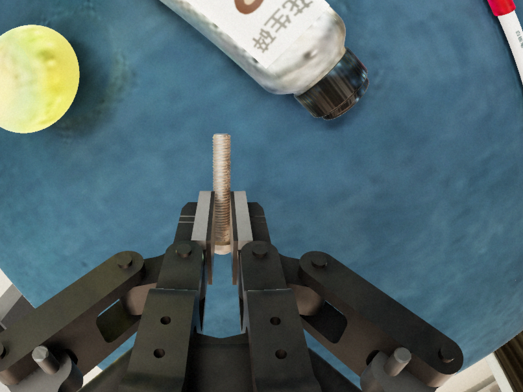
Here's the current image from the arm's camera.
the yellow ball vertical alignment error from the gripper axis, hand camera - Up by 6.0 centimetres
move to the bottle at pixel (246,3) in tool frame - Right by 1.0 centimetres / up by 9.0 centimetres / forward by 2.4 centimetres
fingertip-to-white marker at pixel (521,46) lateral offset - Right by 21.9 centimetres
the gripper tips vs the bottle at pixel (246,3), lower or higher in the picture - Lower
